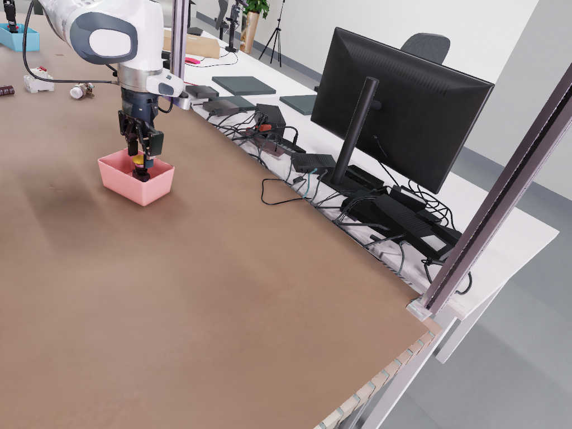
From where this photo was taken, how far away is the cardboard box at column 194, row 44, in cm? Digits only. -> 204.4
how far between the spot at column 400, row 73 and the cardboard box at column 194, row 44
Report lengths in cm. Digits only. -> 139.8
quick q: the spot at column 244, row 207 under 60 centimeters from the cam? Write 1 for yes and 0 for no. -> 0
depth of the spot at column 89, row 232 relative to the spot at column 63, row 32, how much more
Report lengths in cm. Digits only. -> 11.0
is the spot at column 116, row 17 behind the spot at column 86, row 141 depth-wise
Write 1 for yes and 0 for no. -> 0
the spot at column 400, row 73 or the spot at column 224, row 258 nearer to camera -> spot at column 224, row 258
